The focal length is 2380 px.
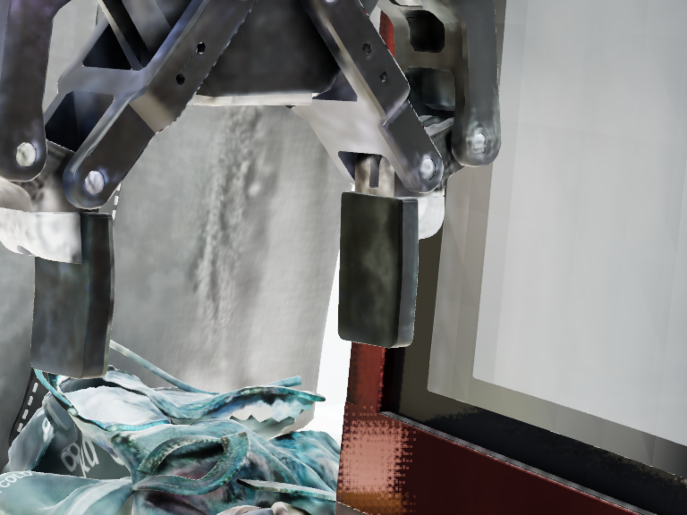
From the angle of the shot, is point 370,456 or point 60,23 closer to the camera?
point 370,456

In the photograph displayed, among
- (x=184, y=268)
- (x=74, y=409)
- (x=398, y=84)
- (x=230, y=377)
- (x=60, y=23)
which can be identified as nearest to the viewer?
(x=398, y=84)

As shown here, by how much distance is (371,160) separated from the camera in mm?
590

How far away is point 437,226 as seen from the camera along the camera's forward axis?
0.595m

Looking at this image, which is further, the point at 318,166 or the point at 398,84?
the point at 318,166

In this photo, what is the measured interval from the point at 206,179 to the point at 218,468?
195 millimetres

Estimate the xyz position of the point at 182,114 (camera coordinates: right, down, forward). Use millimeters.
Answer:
(-69, -61, 1015)

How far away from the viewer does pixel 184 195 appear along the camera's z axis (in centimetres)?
102.5

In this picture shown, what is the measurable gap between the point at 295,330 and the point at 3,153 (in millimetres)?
638

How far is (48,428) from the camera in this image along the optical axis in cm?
93.8

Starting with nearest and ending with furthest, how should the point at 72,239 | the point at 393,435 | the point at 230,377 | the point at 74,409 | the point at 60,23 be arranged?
the point at 72,239, the point at 393,435, the point at 74,409, the point at 60,23, the point at 230,377

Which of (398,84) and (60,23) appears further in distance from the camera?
(60,23)

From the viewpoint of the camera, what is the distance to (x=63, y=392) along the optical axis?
0.915m

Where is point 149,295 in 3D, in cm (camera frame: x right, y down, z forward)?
(-8.3, 1.6, 102.4)

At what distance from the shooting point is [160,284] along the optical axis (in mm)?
1027

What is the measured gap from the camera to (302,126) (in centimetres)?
107.0

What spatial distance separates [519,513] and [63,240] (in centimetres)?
24.9

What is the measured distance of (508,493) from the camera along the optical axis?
73.1cm

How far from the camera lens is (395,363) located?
79.9 centimetres

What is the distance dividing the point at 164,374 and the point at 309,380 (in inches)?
8.68

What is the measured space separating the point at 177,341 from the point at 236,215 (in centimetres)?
6.2

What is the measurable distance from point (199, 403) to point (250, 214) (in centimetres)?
14.4

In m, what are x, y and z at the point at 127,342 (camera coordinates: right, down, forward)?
(-0.093, 0.037, 1.021)
